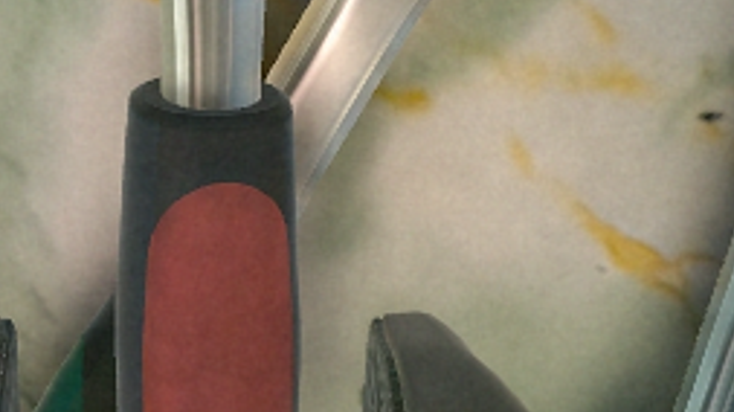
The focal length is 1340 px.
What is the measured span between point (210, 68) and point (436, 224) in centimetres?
4.8

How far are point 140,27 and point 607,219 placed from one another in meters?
0.06

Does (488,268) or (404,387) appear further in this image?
(488,268)

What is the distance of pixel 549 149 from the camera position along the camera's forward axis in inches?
6.22

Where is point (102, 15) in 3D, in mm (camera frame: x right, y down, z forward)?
(-29, -21, 144)

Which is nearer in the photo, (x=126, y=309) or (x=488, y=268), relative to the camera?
(x=126, y=309)

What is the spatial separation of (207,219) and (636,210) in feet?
0.20

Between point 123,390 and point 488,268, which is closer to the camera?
point 123,390

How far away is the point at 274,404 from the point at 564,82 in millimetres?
51

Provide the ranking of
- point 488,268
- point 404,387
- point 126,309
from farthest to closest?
point 488,268, point 126,309, point 404,387

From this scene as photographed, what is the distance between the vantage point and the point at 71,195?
0.507 feet

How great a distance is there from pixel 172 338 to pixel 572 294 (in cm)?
6.0

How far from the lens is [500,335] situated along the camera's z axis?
0.17 metres

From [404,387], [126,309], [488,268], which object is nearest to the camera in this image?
[404,387]

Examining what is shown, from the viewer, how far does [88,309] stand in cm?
16.2

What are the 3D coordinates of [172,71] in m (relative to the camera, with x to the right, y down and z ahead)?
(-0.018, -0.012, 0.122)

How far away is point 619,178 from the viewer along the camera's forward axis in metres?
0.16

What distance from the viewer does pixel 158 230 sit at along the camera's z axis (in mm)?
123

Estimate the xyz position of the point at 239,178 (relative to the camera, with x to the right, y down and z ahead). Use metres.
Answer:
(-0.012, -0.002, 0.122)

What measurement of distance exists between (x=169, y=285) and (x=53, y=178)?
0.04 m

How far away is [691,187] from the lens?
0.532 ft

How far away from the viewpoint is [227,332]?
12.7 centimetres

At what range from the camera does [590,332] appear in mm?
171
